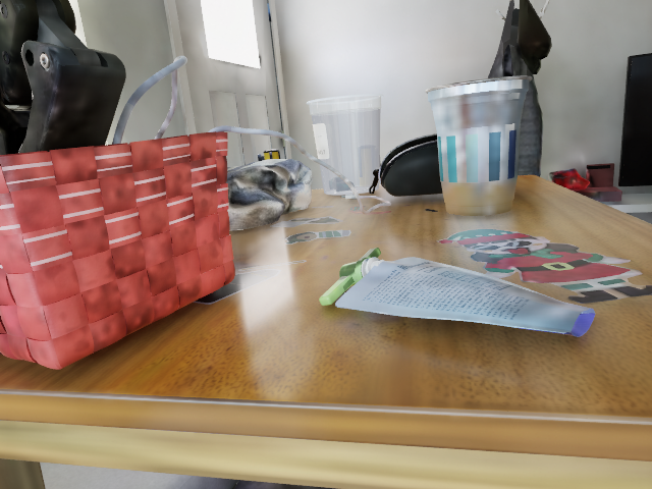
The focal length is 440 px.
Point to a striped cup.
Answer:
(483, 136)

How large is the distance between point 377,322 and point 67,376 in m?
0.139

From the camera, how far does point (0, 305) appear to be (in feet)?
0.608

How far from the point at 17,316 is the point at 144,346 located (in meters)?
0.053

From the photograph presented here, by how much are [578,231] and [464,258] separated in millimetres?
109

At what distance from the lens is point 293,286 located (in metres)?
0.272

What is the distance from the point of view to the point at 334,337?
0.199m

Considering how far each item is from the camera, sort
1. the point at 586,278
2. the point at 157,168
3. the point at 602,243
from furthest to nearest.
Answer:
the point at 602,243 > the point at 586,278 > the point at 157,168

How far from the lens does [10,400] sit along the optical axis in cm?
18.1

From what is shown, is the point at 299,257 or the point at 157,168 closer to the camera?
the point at 157,168

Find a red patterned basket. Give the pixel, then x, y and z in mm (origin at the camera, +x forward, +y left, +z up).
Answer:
[105, 250], at (194, 98, -2)

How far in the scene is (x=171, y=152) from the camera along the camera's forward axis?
21.9cm

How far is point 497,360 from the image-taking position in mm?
168

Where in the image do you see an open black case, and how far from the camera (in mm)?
(401, 171), 527 mm

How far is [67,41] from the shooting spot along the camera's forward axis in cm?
16.3

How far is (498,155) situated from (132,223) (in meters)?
0.321

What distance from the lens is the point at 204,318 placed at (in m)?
0.236

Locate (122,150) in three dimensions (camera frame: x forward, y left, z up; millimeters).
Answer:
(196, 91, 42)

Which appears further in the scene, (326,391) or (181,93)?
(181,93)

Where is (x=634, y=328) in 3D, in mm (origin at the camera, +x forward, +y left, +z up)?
(182, -129, -35)
